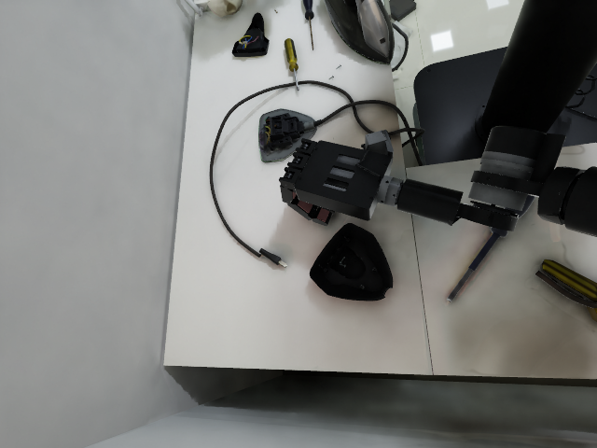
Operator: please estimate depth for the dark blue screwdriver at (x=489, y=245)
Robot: 56.1 centimetres
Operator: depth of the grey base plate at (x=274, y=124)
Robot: 74.6 centimetres
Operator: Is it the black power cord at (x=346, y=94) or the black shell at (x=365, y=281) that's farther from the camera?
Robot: the black power cord
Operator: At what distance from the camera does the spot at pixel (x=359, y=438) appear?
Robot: 55.8 centimetres
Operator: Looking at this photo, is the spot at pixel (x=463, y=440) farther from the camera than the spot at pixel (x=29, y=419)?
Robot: yes
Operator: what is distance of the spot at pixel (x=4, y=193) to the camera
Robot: 44.7 centimetres
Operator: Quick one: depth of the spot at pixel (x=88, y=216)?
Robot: 56.7 centimetres
